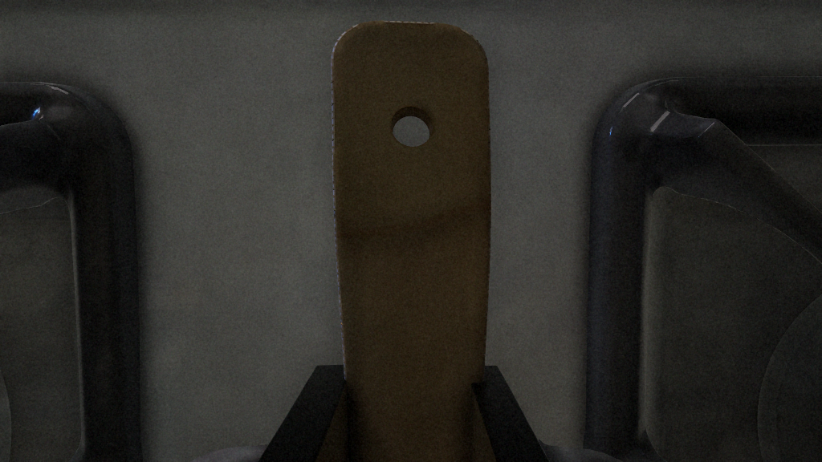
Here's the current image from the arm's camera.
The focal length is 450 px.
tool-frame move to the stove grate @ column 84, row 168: Left 9 centimeters, up 5 centimeters, forward 4 centimeters
